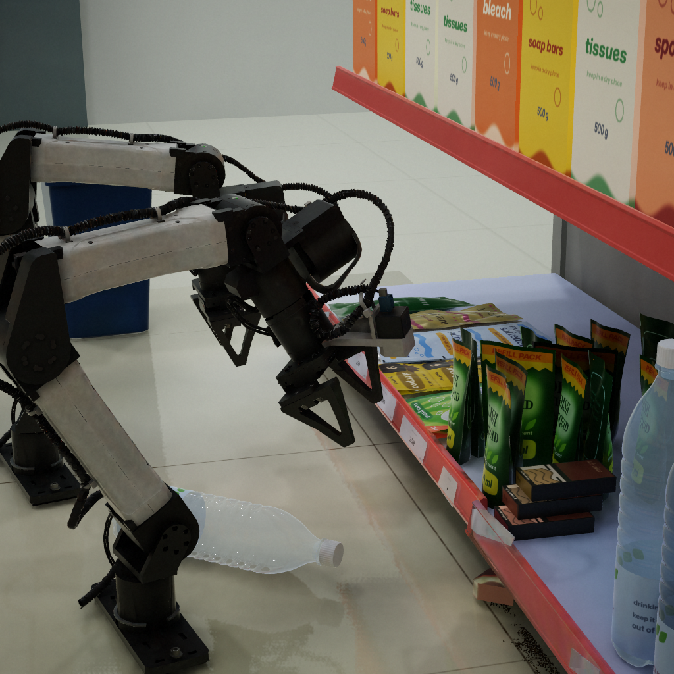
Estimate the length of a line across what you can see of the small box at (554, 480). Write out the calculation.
Physical span ≈ 10.3 cm
Edges: (517, 485), (614, 474)
Apparent span = √((614 - 517)² + (485 - 474)²) = 98 px
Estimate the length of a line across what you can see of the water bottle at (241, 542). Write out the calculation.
Physical span ≈ 7.7 cm
Edges: (237, 567), (250, 502)
Apparent span = √((250 - 237)² + (567 - 502)²) = 66 px
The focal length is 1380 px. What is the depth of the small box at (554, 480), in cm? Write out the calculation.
Depth = focal length × physical span / apparent span = 1380 × 10.3 / 98 = 145.0 cm
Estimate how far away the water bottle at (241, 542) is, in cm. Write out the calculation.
Depth = focal length × physical span / apparent span = 1380 × 7.7 / 66 = 161.0 cm
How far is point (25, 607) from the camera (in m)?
1.538
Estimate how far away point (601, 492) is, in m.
1.466
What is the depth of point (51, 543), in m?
1.690
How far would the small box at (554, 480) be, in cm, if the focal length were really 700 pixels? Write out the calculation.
Depth = focal length × physical span / apparent span = 700 × 10.3 / 98 = 73.6 cm
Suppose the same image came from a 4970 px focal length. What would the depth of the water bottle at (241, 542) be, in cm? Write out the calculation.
Depth = focal length × physical span / apparent span = 4970 × 7.7 / 66 = 579.8 cm
